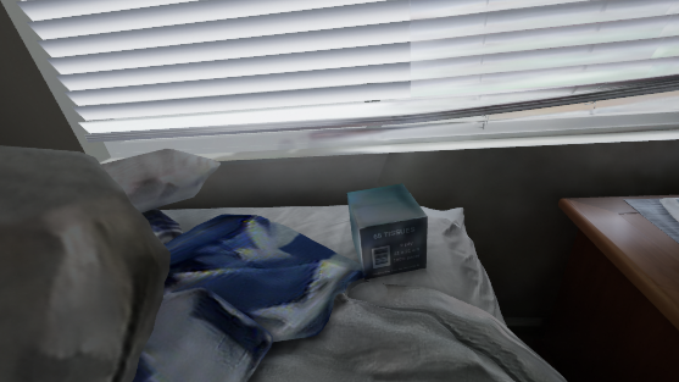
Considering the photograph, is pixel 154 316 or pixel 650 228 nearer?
pixel 154 316

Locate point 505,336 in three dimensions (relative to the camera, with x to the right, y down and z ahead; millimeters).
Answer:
(223, 194, 379)

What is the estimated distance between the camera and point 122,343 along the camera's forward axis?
0.276m

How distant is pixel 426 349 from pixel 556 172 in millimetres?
689

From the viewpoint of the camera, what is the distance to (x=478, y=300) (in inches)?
18.46

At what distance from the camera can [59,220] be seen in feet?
0.892

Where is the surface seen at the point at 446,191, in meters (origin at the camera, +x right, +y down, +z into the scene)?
(0.319, 0.001, 0.855)

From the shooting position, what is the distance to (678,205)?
61.9 cm

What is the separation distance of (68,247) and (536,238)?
41.05 inches

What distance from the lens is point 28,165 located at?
285 mm

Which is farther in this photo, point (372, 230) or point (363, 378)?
point (372, 230)

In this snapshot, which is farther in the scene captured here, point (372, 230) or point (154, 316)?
point (372, 230)

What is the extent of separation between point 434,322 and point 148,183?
0.594 meters

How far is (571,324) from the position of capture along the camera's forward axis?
75.0 centimetres

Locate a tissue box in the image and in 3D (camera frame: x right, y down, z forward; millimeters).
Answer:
(395, 230), at (91, 63, 468)

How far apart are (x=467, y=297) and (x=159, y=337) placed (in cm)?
43.2

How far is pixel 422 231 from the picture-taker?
1.563 feet

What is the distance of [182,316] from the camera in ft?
1.223
